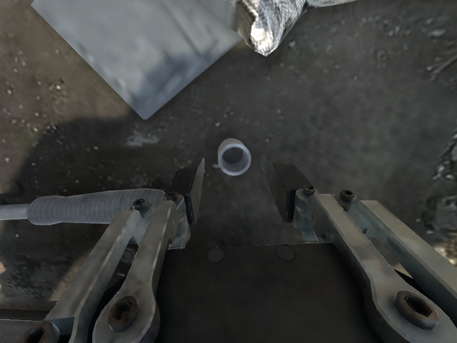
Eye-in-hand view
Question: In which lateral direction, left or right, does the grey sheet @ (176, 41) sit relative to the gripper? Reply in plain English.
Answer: Left!

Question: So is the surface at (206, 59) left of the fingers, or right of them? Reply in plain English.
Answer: It's left for the surface at (206, 59).

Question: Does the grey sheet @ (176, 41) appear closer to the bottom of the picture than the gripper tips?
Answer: No.

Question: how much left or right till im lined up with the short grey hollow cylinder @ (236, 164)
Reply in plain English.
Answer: Looks like 0.5 cm to the right.

